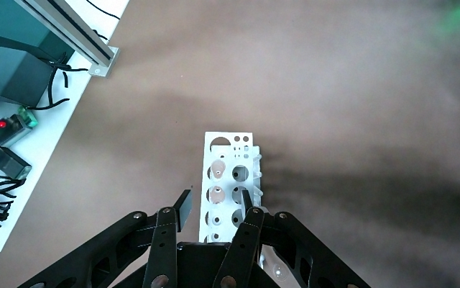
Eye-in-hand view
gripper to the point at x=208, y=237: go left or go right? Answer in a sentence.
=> To line up with the point at x=208, y=237, the gripper must shift left.
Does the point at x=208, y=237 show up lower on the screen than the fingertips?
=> Yes.
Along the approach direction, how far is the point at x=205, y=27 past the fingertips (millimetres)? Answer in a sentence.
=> Counting only the direction the gripper points, the point at x=205, y=27 is ahead of the jaw tips by 263 millimetres.
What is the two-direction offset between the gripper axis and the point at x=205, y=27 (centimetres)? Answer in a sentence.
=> Aligning the claw with the point at x=205, y=27 in gripper coordinates takes 5.0 centimetres left and 33.5 centimetres up.
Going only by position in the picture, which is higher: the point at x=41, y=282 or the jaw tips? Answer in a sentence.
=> The jaw tips are higher in the picture.
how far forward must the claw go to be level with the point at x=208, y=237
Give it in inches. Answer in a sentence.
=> The gripper's remaining advance to be level with the point at x=208, y=237 is 3.7 inches.
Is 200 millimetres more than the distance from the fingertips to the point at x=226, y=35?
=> No.
